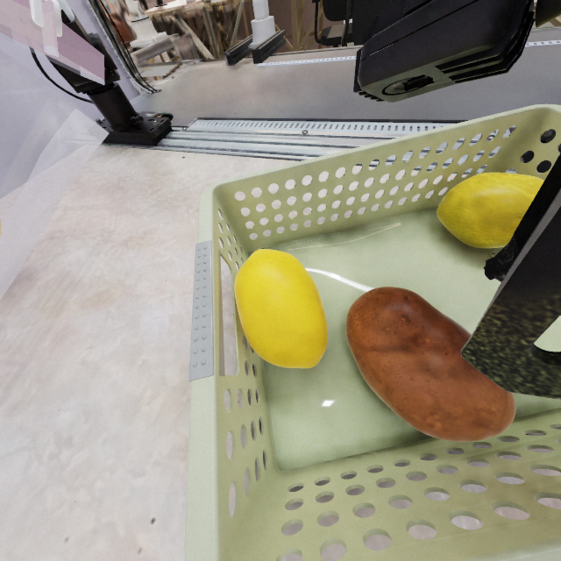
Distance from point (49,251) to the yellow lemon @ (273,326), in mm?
371 millimetres
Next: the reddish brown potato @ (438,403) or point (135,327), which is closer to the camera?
the reddish brown potato @ (438,403)
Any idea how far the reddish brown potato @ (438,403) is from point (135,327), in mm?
245 millimetres
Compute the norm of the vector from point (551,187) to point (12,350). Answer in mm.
430 millimetres
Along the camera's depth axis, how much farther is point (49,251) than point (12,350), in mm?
74 millimetres
